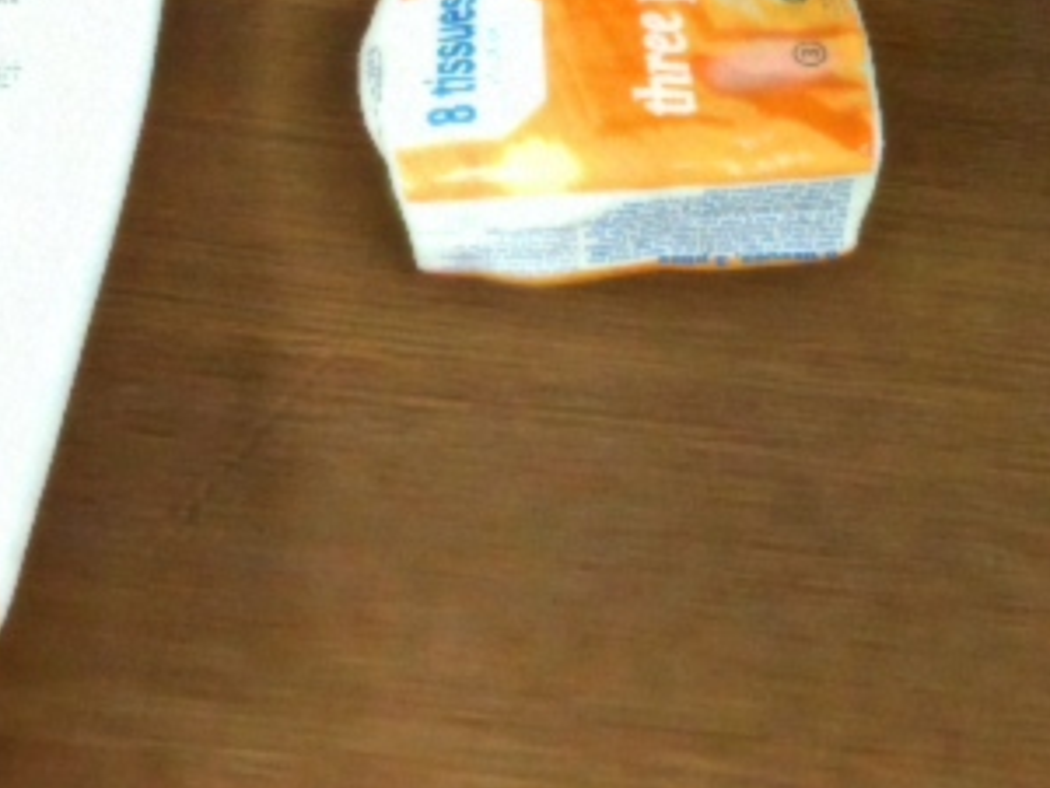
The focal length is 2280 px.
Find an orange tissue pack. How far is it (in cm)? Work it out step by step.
Position in the image: (743, 138)
Opposite edges: (368, 124), (874, 80)
Size in the image = √((874 − 368)² + (124 − 80)²) = 508 px
Real size ≈ 7.5 cm
Depth = focal length × real size / size in the image = 2280 × 7.5 / 508 = 33.7 cm
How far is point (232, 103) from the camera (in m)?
0.373
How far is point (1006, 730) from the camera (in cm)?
30.9
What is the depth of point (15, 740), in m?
0.302
